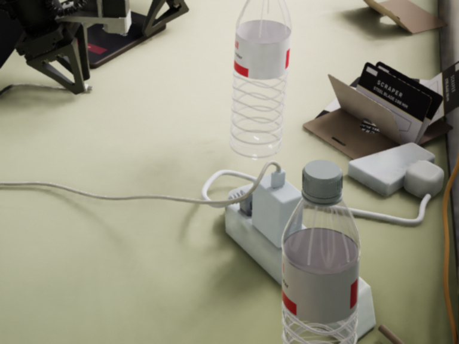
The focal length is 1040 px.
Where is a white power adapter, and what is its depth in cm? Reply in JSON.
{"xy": [408, 163], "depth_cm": 120.9}
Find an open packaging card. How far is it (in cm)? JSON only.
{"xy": [344, 126], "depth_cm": 130.2}
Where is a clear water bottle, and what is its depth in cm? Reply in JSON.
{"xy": [314, 230], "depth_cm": 81.2}
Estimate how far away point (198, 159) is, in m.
1.240
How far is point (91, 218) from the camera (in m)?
1.134
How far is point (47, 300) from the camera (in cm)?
102.0
